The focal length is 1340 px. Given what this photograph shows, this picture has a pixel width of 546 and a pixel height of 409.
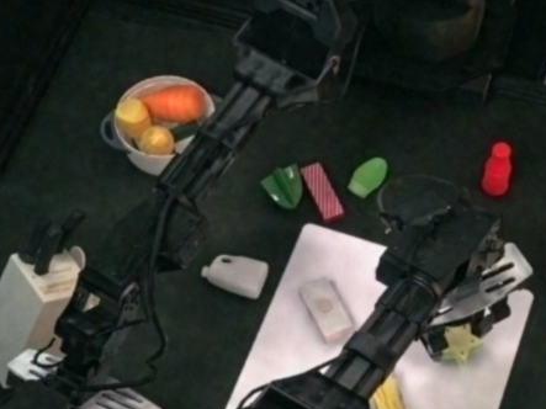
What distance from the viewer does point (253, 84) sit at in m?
1.296

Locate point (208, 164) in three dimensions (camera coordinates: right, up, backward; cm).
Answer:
(-6.0, 3.8, -127.5)

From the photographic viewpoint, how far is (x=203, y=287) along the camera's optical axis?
150.9cm

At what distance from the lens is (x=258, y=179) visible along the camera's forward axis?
158.5cm

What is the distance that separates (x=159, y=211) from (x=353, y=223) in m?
0.364

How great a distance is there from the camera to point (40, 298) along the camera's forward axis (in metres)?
1.356

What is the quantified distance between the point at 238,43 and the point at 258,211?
0.294m

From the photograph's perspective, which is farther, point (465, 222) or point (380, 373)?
point (465, 222)

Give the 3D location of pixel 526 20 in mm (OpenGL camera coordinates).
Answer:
(323, 235, -1702)

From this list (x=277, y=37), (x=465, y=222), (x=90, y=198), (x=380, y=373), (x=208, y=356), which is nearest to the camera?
(x=380, y=373)

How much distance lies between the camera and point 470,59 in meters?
1.614

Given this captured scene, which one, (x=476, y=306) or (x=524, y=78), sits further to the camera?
(x=524, y=78)

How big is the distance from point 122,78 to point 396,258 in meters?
0.604

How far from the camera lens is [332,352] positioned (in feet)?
4.768

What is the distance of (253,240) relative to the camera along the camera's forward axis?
5.051 feet

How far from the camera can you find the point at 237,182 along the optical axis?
5.194 ft

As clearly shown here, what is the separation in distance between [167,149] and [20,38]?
0.234m
